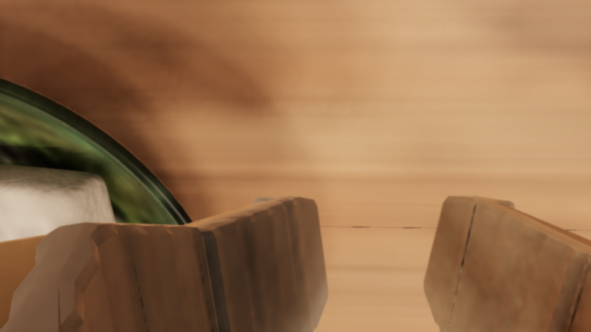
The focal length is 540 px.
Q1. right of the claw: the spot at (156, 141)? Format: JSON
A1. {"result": false}

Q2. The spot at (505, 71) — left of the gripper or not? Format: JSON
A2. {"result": false}

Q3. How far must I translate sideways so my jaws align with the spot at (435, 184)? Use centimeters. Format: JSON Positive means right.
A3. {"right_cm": 4.1}

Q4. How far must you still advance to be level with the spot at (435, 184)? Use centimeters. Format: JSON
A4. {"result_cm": 9.3}

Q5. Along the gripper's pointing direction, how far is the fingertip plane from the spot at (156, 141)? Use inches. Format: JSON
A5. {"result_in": 3.7}

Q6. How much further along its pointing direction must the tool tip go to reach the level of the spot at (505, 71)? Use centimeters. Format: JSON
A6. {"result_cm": 7.9}

